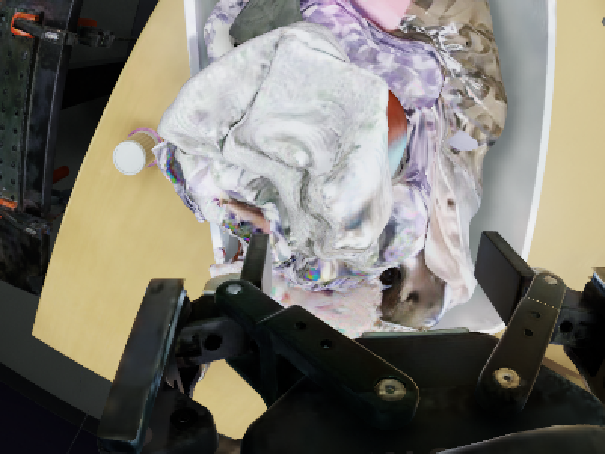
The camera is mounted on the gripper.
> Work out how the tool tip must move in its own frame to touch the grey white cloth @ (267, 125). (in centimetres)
left: 5.2 centimetres; up: 3.2 centimetres; forward: 8.4 centimetres
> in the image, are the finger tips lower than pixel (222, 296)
no
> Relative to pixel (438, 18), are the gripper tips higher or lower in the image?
lower
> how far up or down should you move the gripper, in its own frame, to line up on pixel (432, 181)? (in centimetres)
down: 2.7 centimetres
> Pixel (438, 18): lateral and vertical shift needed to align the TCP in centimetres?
right: 9.0 centimetres; up: 11.6 centimetres
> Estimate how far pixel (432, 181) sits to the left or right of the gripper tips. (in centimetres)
right: 8.2 centimetres
